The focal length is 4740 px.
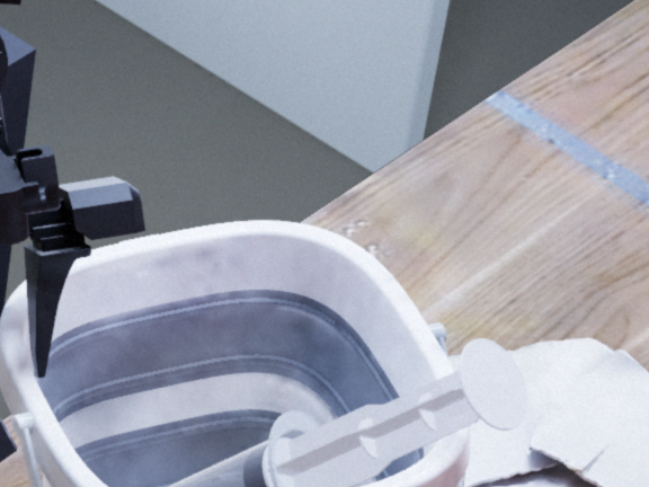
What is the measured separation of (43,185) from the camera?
251.8cm

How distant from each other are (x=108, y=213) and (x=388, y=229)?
1.646 ft

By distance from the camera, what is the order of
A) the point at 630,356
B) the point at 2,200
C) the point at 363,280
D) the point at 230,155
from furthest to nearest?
1. the point at 230,155
2. the point at 630,356
3. the point at 363,280
4. the point at 2,200

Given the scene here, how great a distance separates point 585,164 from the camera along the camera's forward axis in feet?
10.26

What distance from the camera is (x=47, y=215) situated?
101.98 inches

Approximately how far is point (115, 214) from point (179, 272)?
0.438 feet

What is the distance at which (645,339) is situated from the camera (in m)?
3.00

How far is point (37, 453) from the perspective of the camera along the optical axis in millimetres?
2570

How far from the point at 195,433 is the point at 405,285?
290 mm

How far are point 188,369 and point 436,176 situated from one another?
0.41 metres

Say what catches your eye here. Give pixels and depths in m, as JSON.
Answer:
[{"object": "clear syringe", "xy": [272, 472], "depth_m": 2.621}]

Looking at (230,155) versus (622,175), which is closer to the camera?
(622,175)

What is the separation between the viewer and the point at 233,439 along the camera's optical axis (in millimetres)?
2772

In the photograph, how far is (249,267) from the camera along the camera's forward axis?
8.899 feet

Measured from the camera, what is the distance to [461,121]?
10.313 feet

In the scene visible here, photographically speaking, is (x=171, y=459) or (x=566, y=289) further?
(x=566, y=289)

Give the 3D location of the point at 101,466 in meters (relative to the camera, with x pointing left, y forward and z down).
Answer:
(0.129, 2.743, 0.129)

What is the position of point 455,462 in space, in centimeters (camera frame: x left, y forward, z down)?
(-7.2, 258.1, 11.9)
